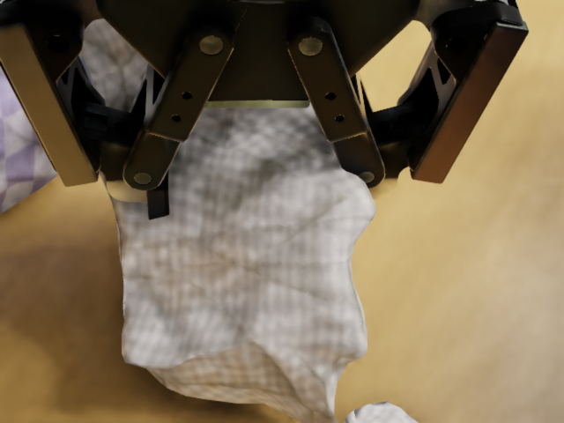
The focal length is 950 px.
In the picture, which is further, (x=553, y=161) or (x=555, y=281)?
(x=553, y=161)

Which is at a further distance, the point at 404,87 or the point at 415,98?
the point at 404,87

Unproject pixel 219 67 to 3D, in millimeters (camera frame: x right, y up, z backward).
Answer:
(-16, 37, -246)

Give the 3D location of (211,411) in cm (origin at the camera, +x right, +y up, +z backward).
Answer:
(-2.4, -6.7, -31.7)

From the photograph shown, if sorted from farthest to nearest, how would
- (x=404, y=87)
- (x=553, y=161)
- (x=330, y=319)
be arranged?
(x=404, y=87), (x=553, y=161), (x=330, y=319)

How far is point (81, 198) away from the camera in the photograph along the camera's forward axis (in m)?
0.378

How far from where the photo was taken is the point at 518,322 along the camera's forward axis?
0.350m

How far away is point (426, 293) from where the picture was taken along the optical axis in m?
0.356

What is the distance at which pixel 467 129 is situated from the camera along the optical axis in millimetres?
272

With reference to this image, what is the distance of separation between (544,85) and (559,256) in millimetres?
104

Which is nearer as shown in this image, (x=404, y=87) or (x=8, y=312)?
(x=8, y=312)

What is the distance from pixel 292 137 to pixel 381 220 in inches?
3.86

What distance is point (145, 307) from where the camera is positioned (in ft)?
0.998

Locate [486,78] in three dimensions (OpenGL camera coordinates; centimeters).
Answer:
(5.6, 3.6, -25.8)

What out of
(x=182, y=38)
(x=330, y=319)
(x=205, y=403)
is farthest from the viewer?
(x=205, y=403)

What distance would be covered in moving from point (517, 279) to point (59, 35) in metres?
0.204

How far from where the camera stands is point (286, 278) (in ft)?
0.931

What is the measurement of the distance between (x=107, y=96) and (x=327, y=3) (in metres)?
0.099

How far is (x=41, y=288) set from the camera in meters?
0.347

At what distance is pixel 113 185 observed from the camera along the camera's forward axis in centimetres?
29.1

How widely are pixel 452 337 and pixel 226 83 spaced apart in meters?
0.140

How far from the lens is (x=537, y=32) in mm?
470

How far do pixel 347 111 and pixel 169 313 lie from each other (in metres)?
0.090
